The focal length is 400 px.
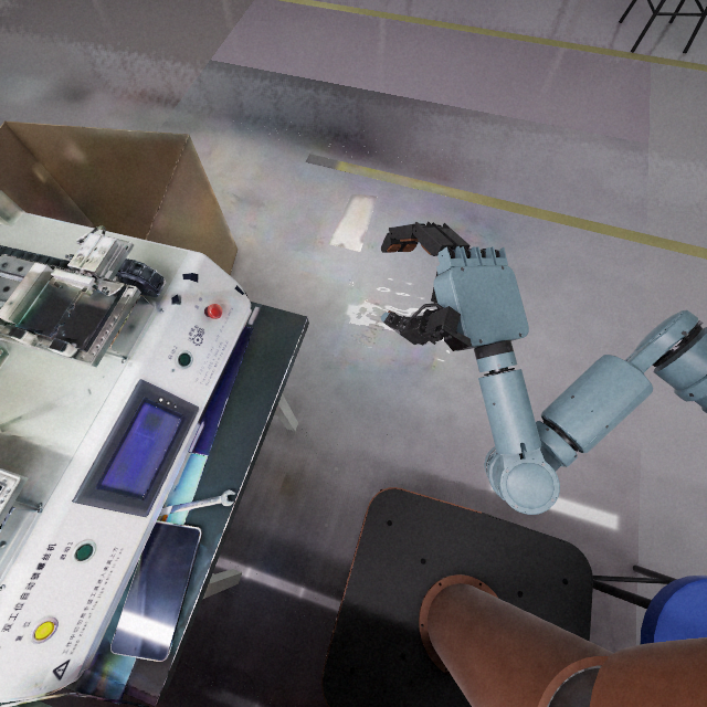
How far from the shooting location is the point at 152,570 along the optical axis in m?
0.510

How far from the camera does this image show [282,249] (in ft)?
5.293

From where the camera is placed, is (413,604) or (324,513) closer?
(413,604)

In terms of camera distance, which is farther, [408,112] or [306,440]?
[408,112]

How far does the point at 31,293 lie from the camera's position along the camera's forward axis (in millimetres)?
446

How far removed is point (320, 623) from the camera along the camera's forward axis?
1.098 metres

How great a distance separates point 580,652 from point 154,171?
59.75 inches

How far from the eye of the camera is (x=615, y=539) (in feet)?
3.850

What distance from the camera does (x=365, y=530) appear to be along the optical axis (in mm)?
946

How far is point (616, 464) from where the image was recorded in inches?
49.59

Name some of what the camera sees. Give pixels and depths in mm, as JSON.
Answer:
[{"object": "black smartphone", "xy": [150, 613], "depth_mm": 492}, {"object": "silver wrench", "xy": [186, 507], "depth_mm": 544}]

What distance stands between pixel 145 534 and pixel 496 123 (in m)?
2.132

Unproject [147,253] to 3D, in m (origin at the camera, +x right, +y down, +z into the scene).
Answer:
(-0.287, -0.139, 0.561)

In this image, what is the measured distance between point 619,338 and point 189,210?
1.502 meters

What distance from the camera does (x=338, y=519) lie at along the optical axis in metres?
1.204

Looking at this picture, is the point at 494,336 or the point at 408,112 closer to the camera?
the point at 494,336

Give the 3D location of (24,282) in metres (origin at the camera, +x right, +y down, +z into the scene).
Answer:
(-0.364, -0.079, 0.446)

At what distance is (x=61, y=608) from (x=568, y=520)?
1.242 meters
